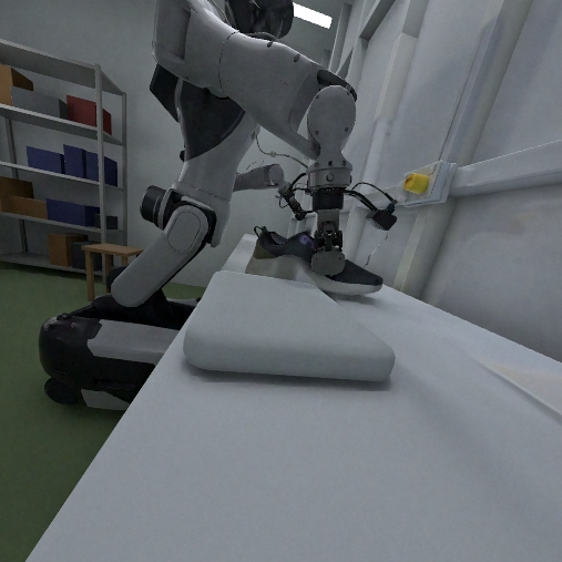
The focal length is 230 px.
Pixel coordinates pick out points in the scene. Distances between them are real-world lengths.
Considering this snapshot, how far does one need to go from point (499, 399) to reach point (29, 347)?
186.3 cm

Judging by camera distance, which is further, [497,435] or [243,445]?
[497,435]

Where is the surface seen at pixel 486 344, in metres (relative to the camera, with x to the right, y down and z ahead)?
(0.302, 0.100, 0.331)

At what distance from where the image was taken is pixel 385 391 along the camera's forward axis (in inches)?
6.48

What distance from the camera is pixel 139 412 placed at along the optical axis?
0.107 meters

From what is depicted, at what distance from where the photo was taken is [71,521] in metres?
0.064

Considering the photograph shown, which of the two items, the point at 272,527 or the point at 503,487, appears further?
the point at 503,487

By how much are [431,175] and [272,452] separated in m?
0.697

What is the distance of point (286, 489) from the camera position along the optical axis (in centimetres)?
8.4

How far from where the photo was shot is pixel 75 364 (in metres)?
0.783

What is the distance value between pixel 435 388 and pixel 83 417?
4.013 feet

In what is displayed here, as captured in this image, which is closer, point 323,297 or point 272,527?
point 272,527

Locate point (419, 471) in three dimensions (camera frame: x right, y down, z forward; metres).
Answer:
(0.068, 0.096, 0.103)

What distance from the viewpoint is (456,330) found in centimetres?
37.2

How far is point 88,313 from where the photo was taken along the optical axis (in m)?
1.133

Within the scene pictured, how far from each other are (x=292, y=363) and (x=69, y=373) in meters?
1.034

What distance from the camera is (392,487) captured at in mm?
93
